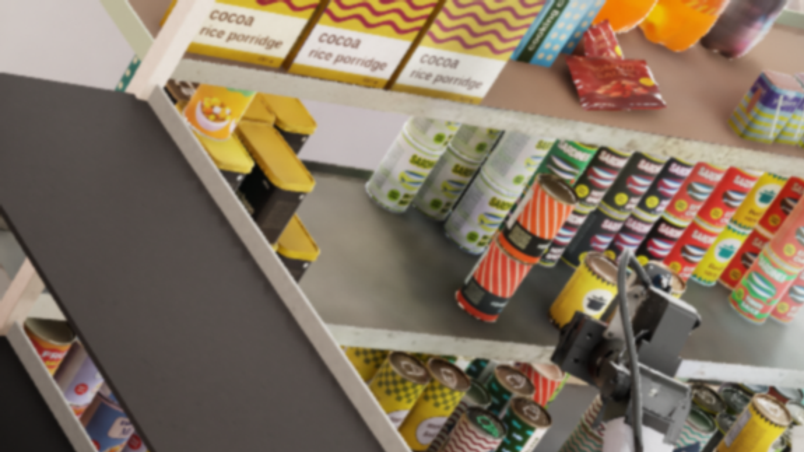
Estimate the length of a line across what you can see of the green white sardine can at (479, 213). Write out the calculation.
Real span ≈ 5.2 cm
Edge pixels: (460, 200), (498, 226)
Span in the image = √((498 − 460)² + (226 − 200)²) = 46 px
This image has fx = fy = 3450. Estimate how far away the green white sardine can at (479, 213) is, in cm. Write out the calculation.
Distance = focal length × real span ÷ span in the image = 3450 × 5.2 ÷ 46 = 390.0 cm
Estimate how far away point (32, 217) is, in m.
2.879
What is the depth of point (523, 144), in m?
3.842
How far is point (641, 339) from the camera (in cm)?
360.6
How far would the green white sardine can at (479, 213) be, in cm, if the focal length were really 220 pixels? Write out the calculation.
Distance = focal length × real span ÷ span in the image = 220 × 5.2 ÷ 46 = 24.9 cm
